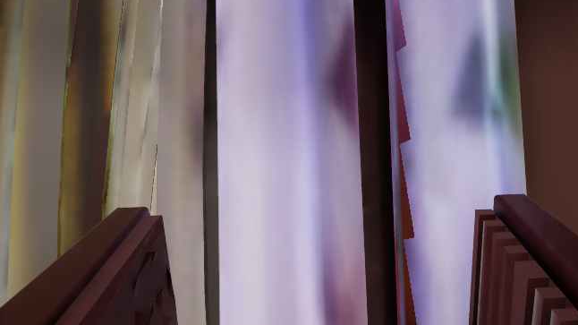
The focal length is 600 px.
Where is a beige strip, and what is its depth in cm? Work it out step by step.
Pixel: (42, 13)
Edges: (14, 139), (62, 142)
Span in the image = sqrt((62 - 14)^2 + (142 - 139)^2) = 48 px
Real span ≈ 1.1 cm
Depth = focal length * real span / span in the image = 600 * 1.1 / 48 = 13.8 cm
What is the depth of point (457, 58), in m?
0.116
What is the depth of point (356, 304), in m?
0.114
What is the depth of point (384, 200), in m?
0.144
